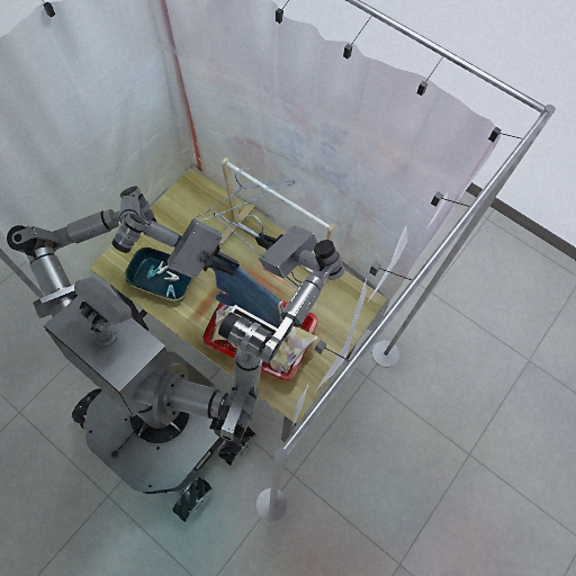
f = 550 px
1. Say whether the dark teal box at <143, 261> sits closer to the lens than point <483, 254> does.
Yes.
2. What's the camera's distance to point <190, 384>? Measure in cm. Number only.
149
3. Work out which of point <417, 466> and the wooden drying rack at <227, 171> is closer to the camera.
wooden drying rack at <227, 171>
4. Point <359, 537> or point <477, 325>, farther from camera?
point <477, 325>
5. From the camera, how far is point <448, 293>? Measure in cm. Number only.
296
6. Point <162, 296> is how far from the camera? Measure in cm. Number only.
203
